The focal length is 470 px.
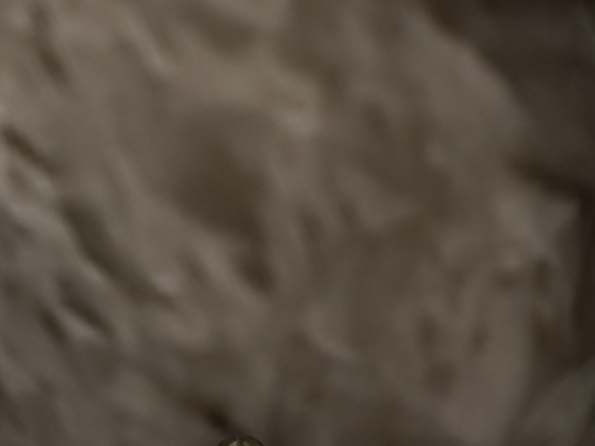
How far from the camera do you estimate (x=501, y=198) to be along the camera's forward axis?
0.082 meters

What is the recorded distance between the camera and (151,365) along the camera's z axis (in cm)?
7.8

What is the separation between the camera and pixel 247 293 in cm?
7.6

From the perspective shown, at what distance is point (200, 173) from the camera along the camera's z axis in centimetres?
7.1

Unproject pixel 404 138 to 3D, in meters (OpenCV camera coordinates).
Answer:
(0.018, -0.014, 0.077)

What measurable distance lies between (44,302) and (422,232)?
0.225 feet

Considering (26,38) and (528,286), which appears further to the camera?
(528,286)

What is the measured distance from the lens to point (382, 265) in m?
0.081

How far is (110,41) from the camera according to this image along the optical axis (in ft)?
0.210

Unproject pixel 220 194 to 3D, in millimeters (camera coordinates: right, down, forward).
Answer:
(-12, -4, 72)

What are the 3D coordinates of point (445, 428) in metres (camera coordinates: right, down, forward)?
(0.033, 0.043, 0.091)

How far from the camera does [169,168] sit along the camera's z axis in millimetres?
70

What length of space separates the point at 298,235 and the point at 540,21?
0.061 meters

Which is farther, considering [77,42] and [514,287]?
[514,287]

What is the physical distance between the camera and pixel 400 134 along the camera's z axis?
0.077 metres

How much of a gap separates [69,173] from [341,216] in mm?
45

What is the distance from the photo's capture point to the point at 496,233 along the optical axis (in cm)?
8.4

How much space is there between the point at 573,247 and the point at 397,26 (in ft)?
0.187

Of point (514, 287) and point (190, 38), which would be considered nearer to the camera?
point (190, 38)

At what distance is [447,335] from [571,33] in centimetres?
6.5

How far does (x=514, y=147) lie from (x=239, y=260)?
53mm
